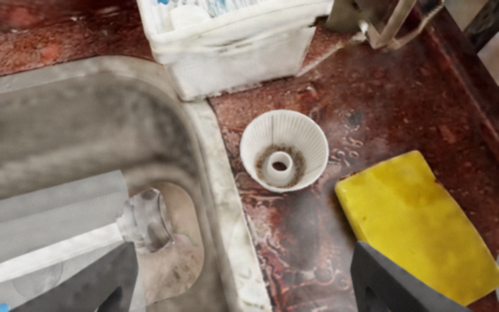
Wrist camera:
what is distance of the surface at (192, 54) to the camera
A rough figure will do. Estimated at 0.23 meters.
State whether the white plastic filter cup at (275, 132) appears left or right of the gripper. For the white plastic filter cup, it's right.
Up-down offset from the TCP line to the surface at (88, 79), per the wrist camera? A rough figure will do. Offset is 0.01 meters up.
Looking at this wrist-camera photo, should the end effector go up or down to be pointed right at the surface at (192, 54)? I'd say up.
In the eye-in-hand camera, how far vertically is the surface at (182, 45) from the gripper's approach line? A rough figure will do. Go 0.05 meters up.
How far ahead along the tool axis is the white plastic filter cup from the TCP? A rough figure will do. Roughly 0.15 meters.
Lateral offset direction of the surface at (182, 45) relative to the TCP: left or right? Left!
